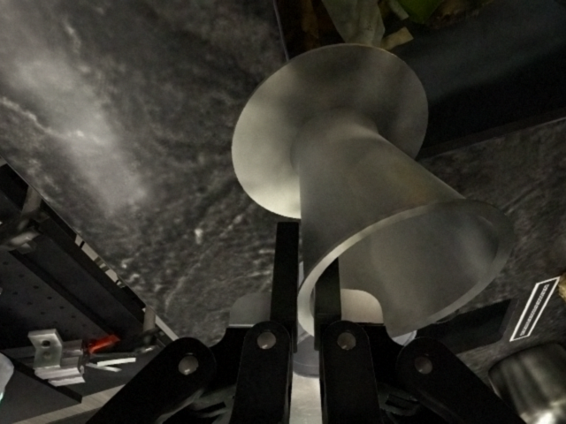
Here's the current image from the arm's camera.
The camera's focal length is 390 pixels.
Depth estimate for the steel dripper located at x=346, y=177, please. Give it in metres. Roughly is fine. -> 0.12 metres
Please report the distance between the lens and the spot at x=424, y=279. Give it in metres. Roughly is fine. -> 0.15 metres
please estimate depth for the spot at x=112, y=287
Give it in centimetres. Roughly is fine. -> 55 centimetres
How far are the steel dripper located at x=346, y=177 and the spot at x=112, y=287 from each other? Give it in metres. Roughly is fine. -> 0.51 metres
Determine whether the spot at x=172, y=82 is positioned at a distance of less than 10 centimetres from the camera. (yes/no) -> no
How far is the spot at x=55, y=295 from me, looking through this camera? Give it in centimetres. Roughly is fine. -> 51 centimetres
